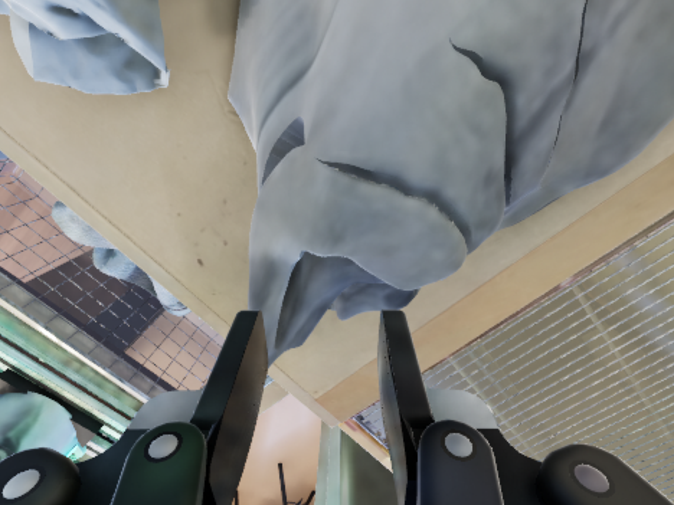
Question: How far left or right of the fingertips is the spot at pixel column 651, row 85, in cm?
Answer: Right by 19.5 centimeters.

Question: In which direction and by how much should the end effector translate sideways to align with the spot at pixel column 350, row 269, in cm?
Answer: Right by 1.1 centimeters.

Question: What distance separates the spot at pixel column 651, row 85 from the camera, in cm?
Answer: 21.0 centimeters.

